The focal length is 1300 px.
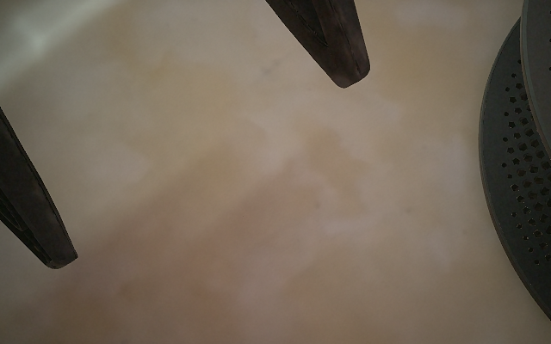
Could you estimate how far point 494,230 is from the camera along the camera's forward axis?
44.2 centimetres

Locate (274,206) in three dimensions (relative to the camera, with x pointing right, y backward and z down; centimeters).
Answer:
(0.0, -44.1, 1.2)

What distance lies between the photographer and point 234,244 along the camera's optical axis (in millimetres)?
434

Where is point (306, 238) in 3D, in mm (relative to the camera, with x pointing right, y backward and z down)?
(11, -437, 22)

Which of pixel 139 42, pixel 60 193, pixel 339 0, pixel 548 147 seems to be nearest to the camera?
pixel 339 0

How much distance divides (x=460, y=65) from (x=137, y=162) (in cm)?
12.2

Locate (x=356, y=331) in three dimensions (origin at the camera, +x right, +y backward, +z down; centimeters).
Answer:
(2.6, -42.2, 5.2)

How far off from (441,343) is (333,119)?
8.9 centimetres

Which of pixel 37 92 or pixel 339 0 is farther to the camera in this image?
pixel 37 92

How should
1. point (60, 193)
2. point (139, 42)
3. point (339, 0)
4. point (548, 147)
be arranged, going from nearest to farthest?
1. point (339, 0)
2. point (548, 147)
3. point (60, 193)
4. point (139, 42)

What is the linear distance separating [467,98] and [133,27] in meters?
0.12

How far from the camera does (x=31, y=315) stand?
418 mm

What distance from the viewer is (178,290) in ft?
1.40

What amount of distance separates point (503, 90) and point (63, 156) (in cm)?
15.7

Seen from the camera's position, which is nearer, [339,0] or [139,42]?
[339,0]

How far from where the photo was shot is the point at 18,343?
41.4cm

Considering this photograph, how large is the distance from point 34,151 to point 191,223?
0.06 metres

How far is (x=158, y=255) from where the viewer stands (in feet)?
1.41

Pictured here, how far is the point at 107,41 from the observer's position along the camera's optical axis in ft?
1.53

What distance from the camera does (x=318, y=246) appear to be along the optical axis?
17.14 inches

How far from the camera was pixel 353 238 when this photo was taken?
0.44 m

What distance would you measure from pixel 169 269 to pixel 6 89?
9.0 cm
